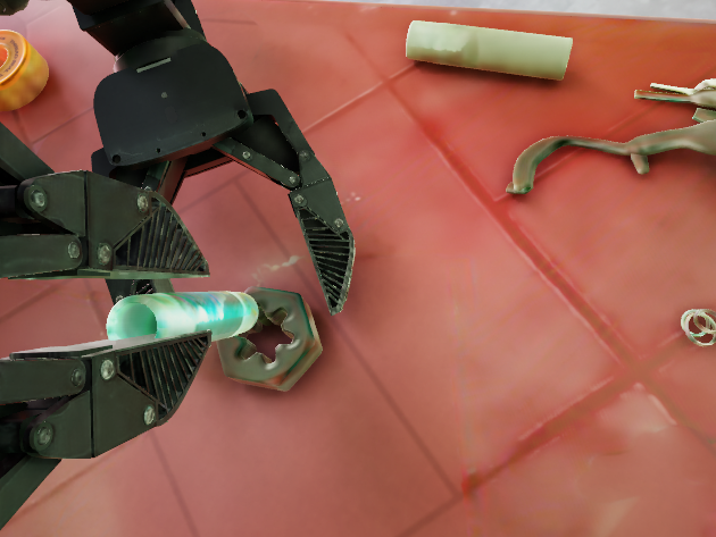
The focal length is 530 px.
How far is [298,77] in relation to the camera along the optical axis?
1.259 ft

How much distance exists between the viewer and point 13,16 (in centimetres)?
45.1

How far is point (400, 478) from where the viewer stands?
27.7 centimetres

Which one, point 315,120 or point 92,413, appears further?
point 315,120

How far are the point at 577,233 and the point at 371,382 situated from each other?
0.15m

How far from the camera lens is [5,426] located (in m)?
0.11

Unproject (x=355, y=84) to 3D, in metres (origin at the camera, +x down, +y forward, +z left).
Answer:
(-0.131, 0.375, 0.002)

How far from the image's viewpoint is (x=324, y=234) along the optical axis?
0.915ft

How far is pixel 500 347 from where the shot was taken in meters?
0.29

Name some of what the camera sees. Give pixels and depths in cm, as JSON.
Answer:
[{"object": "pipe nipple", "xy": [225, 315], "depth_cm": 21.3}, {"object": "hexagonal threading die", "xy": [265, 374], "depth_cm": 28.4}, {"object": "short pale green pipe", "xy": [421, 42], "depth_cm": 35.3}]

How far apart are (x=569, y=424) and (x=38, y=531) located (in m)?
0.30

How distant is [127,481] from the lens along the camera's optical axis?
296mm

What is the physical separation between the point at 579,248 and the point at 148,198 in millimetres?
246

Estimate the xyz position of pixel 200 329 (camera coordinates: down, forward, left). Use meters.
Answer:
(0.022, 0.191, 0.057)

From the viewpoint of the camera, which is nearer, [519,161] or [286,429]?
[286,429]

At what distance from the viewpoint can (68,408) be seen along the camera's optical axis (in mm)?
116

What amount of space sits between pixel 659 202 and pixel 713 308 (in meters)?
0.07

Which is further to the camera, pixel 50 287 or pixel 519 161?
pixel 50 287
